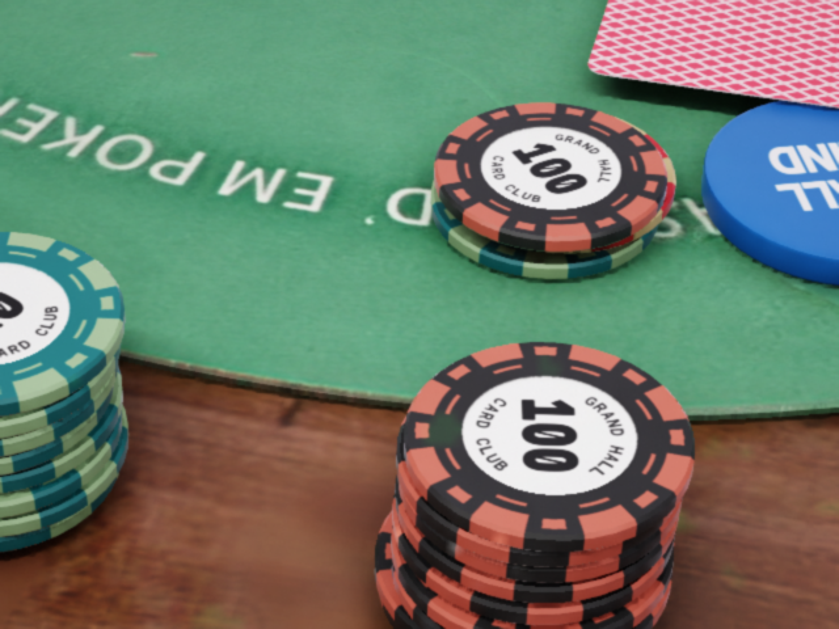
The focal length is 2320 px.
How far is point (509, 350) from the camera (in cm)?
32.9
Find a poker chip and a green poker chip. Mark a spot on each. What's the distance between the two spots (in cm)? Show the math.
Poker chip: at (539, 156), depth ~ 39.7 cm
Green poker chip: at (28, 522), depth ~ 33.5 cm
Gap across the image ~ 9.6 cm
Depth gap = 39.7 - 33.5 = 6.2 cm
Distance = sqrt(gap across the image**2 + depth gap**2) = sqrt(9.6**2 + 6.2**2) = 11.4 cm
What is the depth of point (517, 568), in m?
0.306
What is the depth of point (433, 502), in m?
0.308
